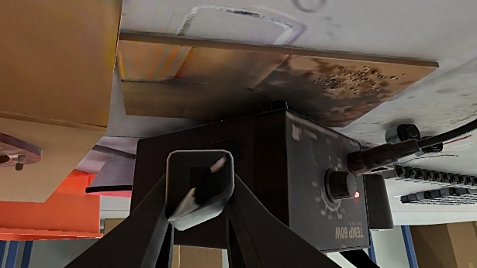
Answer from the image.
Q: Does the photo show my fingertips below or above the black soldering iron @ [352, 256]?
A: above
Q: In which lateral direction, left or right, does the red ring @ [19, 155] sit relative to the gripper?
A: left
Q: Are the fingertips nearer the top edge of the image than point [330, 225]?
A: yes
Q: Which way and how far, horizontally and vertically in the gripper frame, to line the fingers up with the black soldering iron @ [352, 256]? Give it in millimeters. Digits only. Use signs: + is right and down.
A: [130, 187]
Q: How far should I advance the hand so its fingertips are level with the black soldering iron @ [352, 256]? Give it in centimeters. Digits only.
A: 10.9
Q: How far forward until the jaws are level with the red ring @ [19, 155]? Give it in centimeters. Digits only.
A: 0.8
